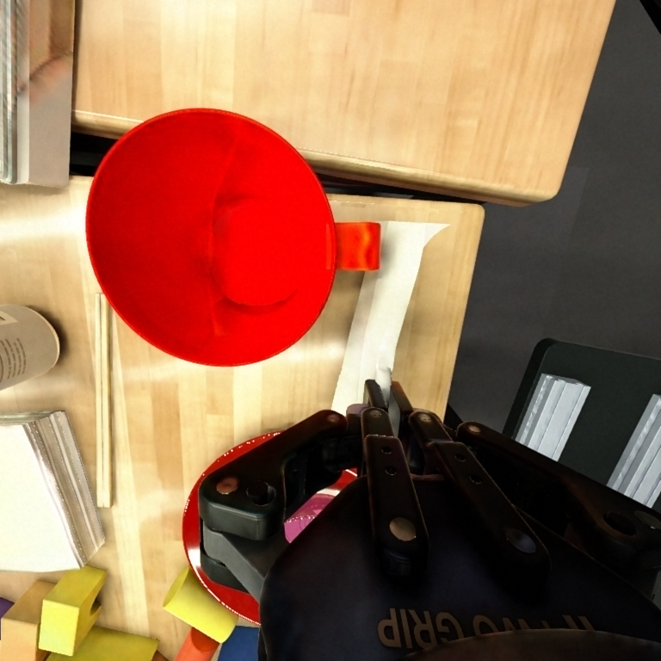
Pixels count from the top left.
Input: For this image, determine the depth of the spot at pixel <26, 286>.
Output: 24 centimetres
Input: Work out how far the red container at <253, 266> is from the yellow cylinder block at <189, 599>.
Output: 35 centimetres
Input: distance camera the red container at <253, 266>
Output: 23 centimetres
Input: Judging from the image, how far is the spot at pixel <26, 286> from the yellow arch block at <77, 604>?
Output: 32 centimetres
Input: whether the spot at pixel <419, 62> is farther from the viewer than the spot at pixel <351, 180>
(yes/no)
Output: No
